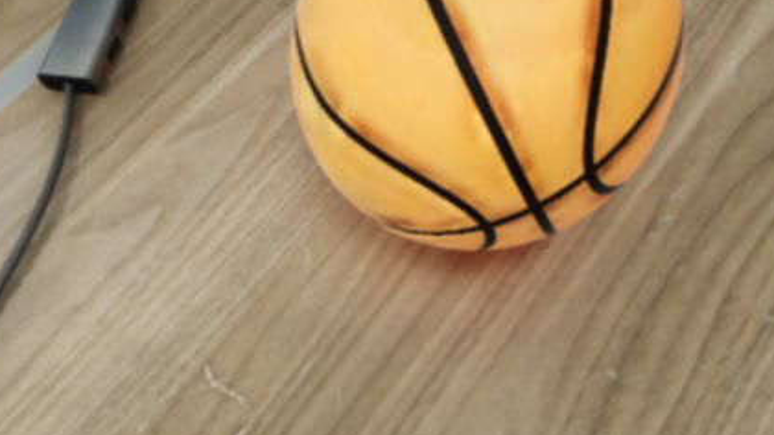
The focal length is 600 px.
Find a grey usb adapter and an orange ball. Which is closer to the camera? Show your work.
Grey usb adapter: at (72, 56), depth ≈ 26.9 cm
Orange ball: at (426, 76), depth ≈ 14.4 cm
Depths: 14.4 < 26.9
Answer: orange ball
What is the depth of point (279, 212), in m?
0.246
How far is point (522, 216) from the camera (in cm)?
16.6
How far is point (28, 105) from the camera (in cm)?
27.5
